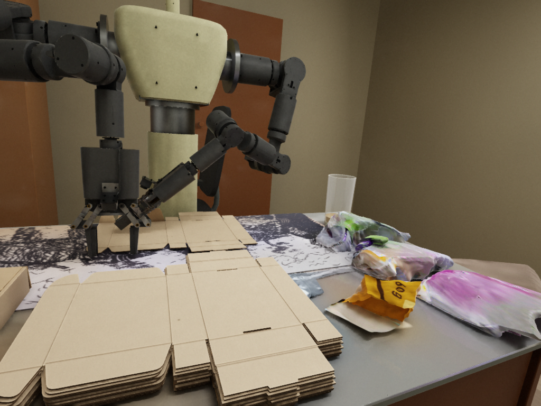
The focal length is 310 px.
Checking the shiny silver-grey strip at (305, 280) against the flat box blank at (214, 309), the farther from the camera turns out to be the shiny silver-grey strip.
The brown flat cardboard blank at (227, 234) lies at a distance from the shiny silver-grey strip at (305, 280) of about 278 millimeters.
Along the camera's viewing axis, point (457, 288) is 509 millimeters out.
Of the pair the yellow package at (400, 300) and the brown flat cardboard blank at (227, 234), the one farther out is the brown flat cardboard blank.
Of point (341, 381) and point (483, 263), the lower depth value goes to point (341, 381).
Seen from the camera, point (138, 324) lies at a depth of 383 millimeters.
